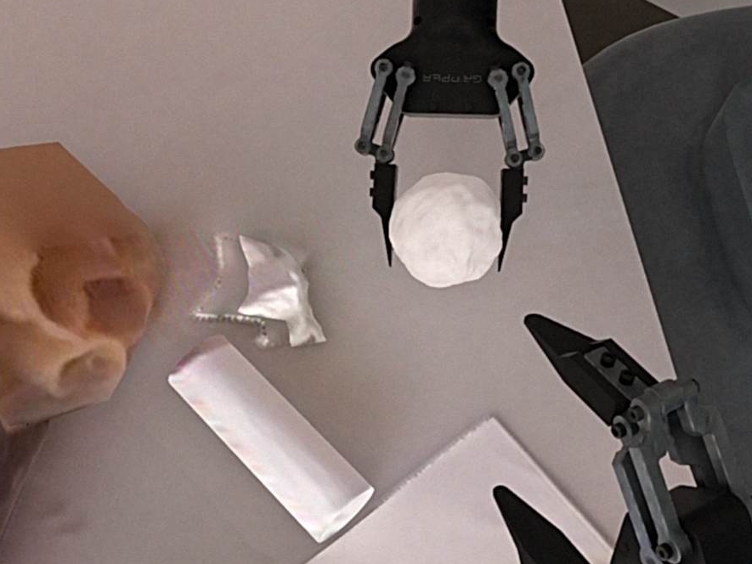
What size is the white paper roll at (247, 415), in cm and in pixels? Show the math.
Physical size ≈ 13.4 cm
Edge pixels: (187, 353), (349, 519)
Size in pixels = √((349 - 187)² + (519 - 353)²) = 232 px
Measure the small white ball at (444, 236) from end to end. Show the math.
Physical size ≈ 6.5 cm
Edge pixels: (441, 173), (448, 286)
Size in pixels = √((448 - 441)² + (286 - 173)²) = 113 px
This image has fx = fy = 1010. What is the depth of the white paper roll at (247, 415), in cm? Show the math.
Distance = focal length · physical size / size in pixels = 1010 · 13.4 / 232 = 58.3 cm
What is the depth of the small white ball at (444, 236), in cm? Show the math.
Distance = focal length · physical size / size in pixels = 1010 · 6.5 / 113 = 58.1 cm
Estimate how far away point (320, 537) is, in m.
0.56
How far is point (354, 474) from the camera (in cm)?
55.9
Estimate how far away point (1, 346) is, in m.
0.57
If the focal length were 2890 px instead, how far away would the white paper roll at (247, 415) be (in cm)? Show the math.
Distance = focal length · physical size / size in pixels = 2890 · 13.4 / 232 = 166.9 cm
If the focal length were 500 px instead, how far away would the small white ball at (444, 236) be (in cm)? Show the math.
Distance = focal length · physical size / size in pixels = 500 · 6.5 / 113 = 28.8 cm
